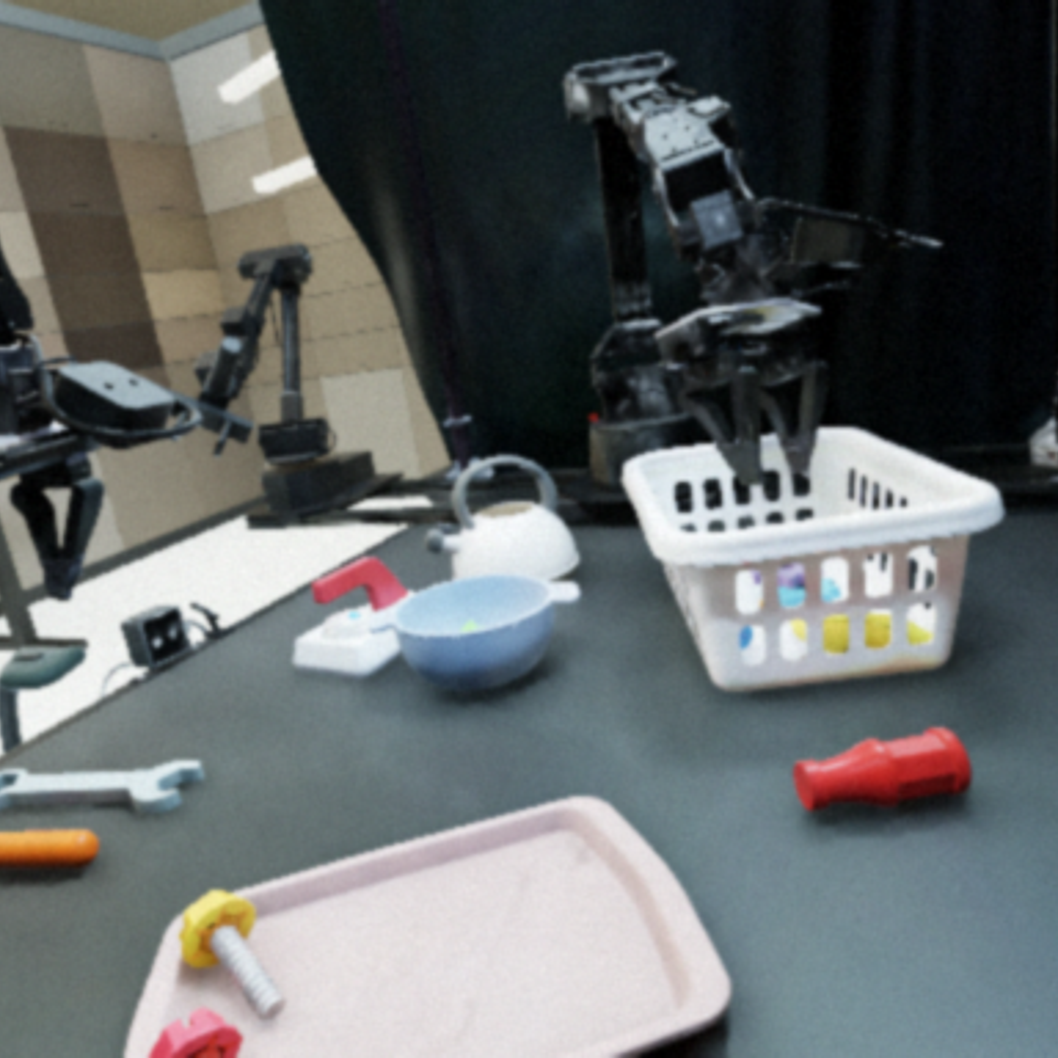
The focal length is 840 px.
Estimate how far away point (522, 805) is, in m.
0.45
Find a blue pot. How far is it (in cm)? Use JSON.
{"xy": [519, 648], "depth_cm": 57.2}
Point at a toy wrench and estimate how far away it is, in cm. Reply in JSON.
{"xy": [48, 789], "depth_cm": 53.3}
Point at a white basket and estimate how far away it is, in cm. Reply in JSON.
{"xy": [949, 519], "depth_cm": 46.1}
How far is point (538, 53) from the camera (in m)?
1.04
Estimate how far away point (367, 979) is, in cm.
34.5
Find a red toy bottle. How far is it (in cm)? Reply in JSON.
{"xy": [888, 767], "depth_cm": 39.0}
